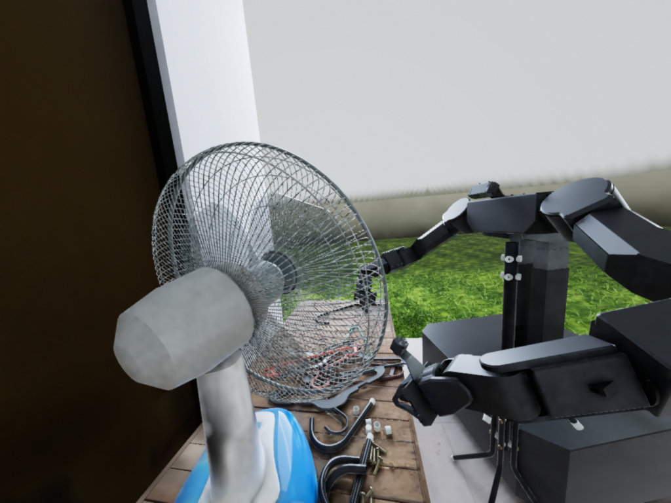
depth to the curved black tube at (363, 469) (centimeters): 38.3
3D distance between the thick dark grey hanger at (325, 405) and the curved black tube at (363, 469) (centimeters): 17.0
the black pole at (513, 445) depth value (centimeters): 53.7
